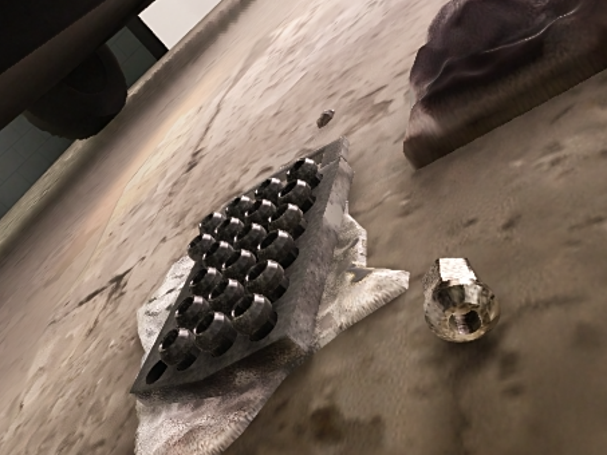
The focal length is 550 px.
Q: In terms of depth, which comes first from the camera: the dark grey tray at (209, 376) or the point at (548, 236)?
(a) the point at (548, 236)
(b) the dark grey tray at (209, 376)
A: (a) the point at (548, 236)
Q: How far would I have to move to get from the point at (548, 236) to the dark grey tray at (209, 376) in a straight line?
(a) 23.3 centimeters
(b) 11.2 centimeters
(c) 7.8 centimeters
(d) 16.2 centimeters
A: (d) 16.2 centimeters
Q: Of the point at (93, 296) and the point at (583, 351), which is a longer way from the camera?
(a) the point at (93, 296)
(b) the point at (583, 351)
A: (a) the point at (93, 296)
